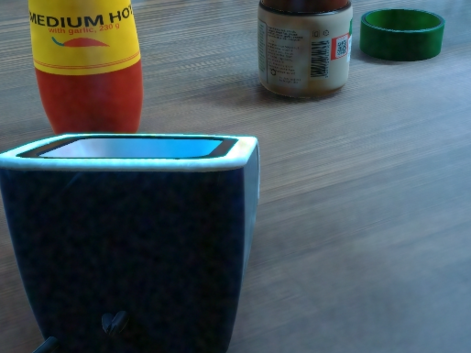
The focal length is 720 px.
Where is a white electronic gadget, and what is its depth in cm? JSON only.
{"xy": [170, 241], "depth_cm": 24.7}
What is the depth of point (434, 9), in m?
0.699
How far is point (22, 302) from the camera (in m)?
0.320
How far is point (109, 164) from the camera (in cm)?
23.4
